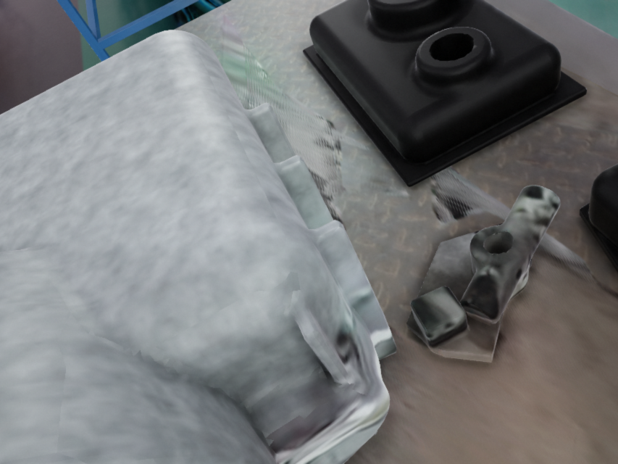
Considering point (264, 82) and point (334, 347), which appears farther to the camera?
point (264, 82)

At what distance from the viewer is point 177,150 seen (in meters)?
0.365

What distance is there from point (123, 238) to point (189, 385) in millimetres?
105

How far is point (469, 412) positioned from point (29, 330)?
0.330 metres

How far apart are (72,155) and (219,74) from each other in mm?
142

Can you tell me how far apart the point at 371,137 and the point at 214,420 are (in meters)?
0.453

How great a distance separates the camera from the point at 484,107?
1.840 feet

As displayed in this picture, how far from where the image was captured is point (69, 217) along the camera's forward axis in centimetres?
35.9

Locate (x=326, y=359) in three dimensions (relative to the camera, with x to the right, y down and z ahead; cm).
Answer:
(1.0, 7.5, 29.9)

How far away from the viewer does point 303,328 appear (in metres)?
0.279

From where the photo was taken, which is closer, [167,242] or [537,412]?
[167,242]

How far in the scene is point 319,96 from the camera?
2.454 ft

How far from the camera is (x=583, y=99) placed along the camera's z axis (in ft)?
1.909

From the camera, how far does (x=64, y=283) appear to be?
315mm

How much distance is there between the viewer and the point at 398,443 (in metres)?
0.421

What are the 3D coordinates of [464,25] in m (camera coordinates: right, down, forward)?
(0.192, -0.255, 0.622)

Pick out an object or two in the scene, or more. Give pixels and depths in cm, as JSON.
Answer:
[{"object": "metal bracket", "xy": [453, 317], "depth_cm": 42.1}]
